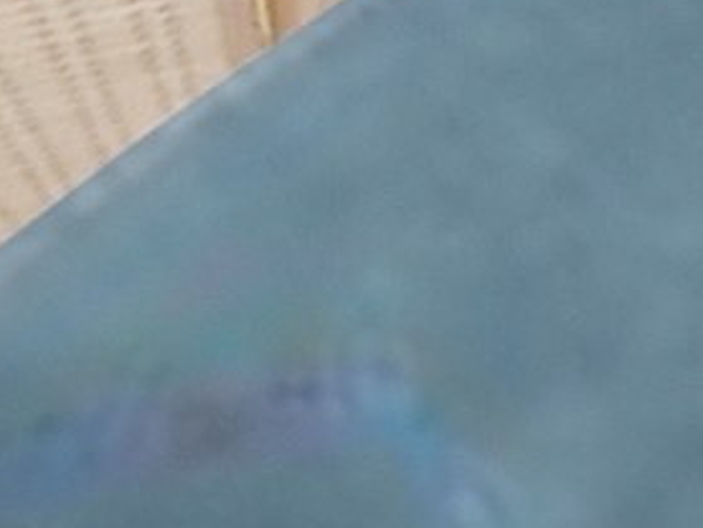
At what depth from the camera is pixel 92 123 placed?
572 millimetres

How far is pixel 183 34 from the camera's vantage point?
0.524m

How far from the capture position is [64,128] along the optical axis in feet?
1.864

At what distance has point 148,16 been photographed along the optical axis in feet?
1.652

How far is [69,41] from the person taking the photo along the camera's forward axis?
0.503m

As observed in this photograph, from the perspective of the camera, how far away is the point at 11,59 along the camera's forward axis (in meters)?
0.502

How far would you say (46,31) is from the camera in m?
0.492
